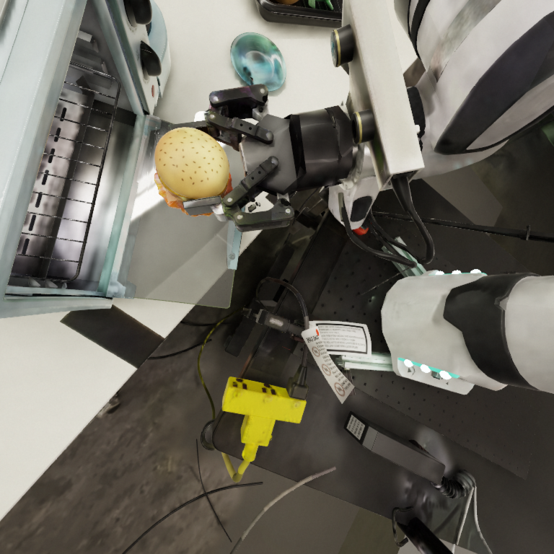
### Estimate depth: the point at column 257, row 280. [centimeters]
114.3

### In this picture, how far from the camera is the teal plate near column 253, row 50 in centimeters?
39.4

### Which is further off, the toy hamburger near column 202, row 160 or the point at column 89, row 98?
point at column 89, row 98

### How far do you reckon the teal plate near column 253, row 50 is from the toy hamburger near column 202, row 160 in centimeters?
36.1

